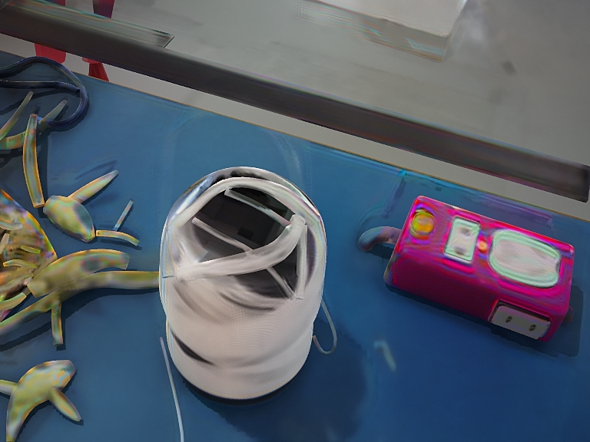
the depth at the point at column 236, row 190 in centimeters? roughly 27.8 cm
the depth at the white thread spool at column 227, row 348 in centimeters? roughly 26.2 cm
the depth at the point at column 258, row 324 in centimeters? roughly 25.3 cm
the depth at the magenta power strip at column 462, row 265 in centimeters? roughly 33.4 cm
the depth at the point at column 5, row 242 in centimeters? roughly 33.2 cm
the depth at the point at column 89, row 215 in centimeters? roughly 37.1 cm
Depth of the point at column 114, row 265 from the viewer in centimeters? roughly 34.5 cm
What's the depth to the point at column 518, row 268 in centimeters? roughly 33.4 cm
